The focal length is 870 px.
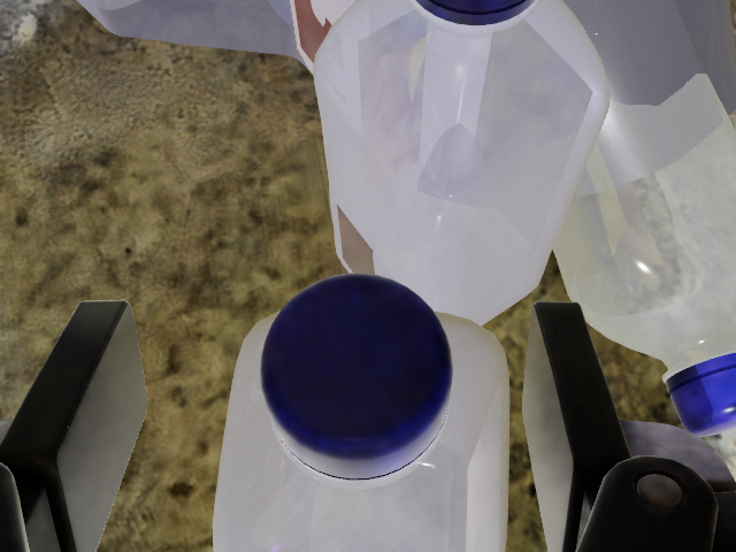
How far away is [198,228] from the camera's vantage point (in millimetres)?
345

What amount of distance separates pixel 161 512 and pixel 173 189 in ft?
0.416

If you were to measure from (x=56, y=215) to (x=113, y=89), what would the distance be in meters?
0.062

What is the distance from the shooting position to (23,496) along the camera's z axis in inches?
3.89

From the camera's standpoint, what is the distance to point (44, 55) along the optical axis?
380 mm

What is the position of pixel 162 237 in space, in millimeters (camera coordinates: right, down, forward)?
(-80, -15, 343)

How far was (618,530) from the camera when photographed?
0.284 ft

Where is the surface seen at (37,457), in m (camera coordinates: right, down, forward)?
(-0.038, 0.021, 0.101)

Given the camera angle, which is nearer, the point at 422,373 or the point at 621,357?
the point at 422,373

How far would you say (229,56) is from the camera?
378 mm

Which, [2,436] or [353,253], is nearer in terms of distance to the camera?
[2,436]

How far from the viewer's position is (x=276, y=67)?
37.5cm

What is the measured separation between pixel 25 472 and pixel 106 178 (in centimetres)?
26.9

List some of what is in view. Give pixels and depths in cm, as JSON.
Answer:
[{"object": "bottle", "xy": [452, 178], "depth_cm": 20.1}]

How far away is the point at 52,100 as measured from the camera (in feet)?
1.215

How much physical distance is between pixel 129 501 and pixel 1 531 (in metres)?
0.227

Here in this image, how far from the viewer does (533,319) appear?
13.0cm

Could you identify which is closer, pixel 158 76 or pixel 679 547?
pixel 679 547
